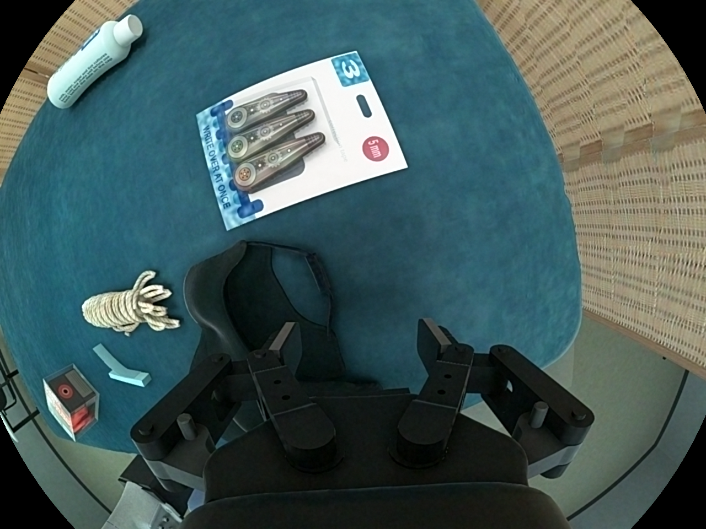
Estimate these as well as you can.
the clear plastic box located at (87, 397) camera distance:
24.0 cm
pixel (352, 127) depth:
20.4 cm
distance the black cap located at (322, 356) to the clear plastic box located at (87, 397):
43.9 cm
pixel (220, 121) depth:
20.2 cm
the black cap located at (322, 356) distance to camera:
23.2 cm
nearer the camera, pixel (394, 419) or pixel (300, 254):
Pixel (394, 419)
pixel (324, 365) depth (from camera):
23.3 cm
